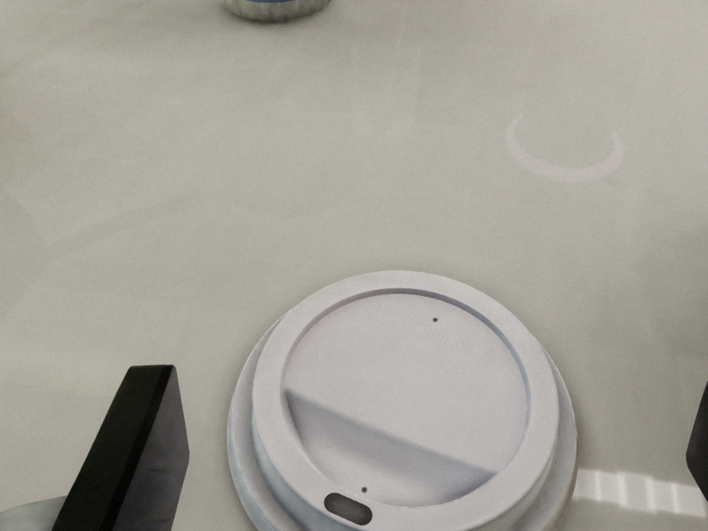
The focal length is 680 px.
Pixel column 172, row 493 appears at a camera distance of 10.5 centimeters.
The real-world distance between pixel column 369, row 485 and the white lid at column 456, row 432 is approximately 2.4 centimeters.
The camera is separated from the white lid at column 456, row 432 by 16.3 centimeters.
